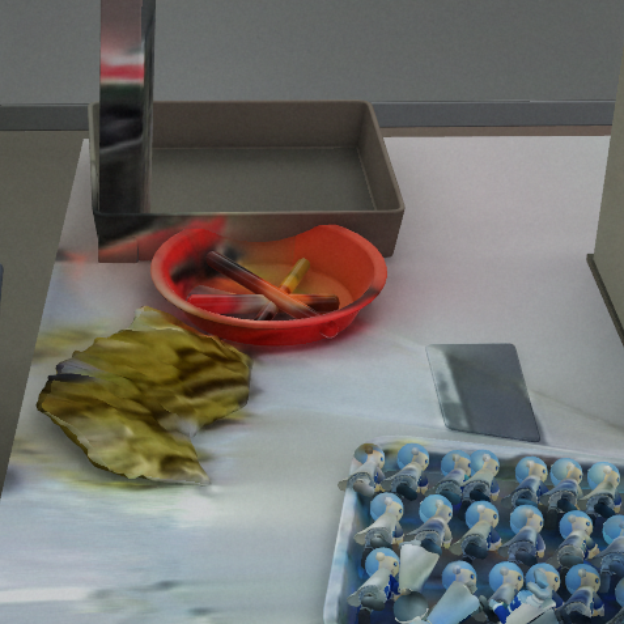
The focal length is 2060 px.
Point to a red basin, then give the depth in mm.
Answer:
[294, 271], 1776 mm

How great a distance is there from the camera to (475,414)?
1628 mm

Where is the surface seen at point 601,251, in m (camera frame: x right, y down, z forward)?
(0.256, -0.053, 1.818)

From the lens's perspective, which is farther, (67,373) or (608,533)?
(67,373)

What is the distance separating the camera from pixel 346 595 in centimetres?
140.1

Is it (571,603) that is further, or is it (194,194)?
(194,194)

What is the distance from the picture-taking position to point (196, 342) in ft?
5.497

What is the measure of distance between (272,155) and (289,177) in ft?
0.161

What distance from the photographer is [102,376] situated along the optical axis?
1.617 m

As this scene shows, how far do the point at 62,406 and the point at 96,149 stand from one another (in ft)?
1.348

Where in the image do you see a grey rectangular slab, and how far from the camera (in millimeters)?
[493,400], 1645 millimeters

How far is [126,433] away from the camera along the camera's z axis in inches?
60.63

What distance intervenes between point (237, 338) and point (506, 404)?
231 mm

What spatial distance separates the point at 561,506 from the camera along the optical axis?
58.33 inches

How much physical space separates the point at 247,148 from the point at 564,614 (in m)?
0.789

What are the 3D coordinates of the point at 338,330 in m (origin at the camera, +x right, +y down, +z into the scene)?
(0.022, 0.015, 1.702)

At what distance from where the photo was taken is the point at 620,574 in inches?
56.01

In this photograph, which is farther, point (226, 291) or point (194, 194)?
point (194, 194)

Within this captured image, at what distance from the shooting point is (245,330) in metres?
1.687
